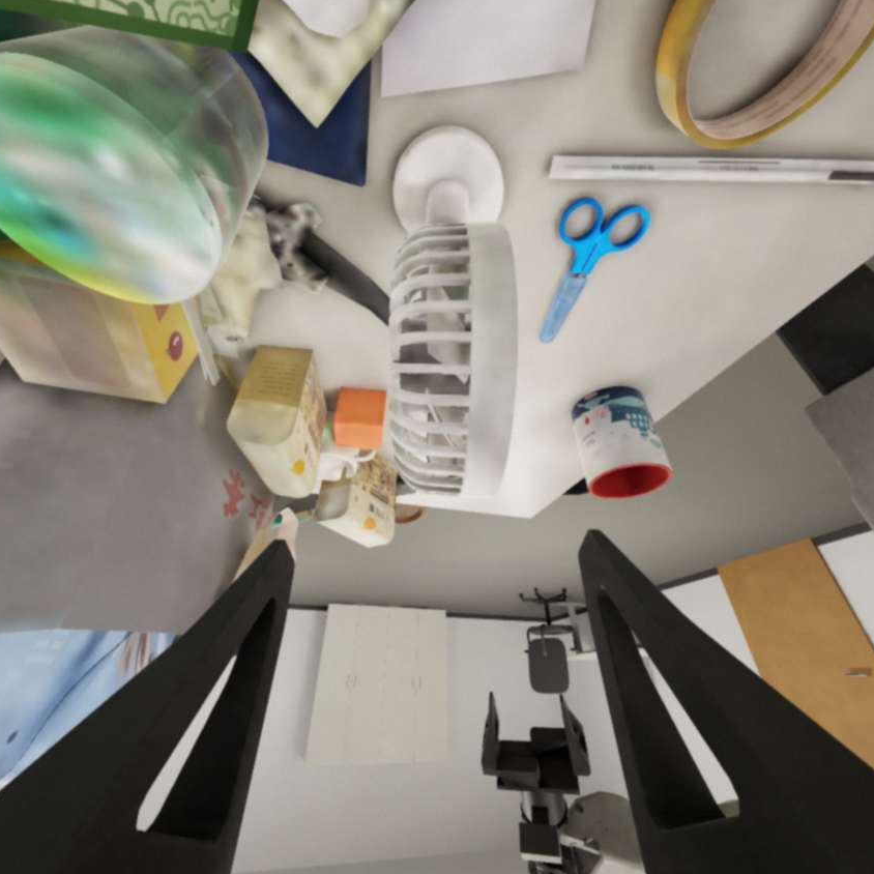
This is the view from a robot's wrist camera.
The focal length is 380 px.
the white desk fan or the translucent jar in front: the translucent jar
grip width for the white desk fan: 37 mm
the white desk fan at 437,188 distance from the translucent jar at 66,148: 166 mm
the blue scissors at 589,242 distance from viewpoint: 272 mm
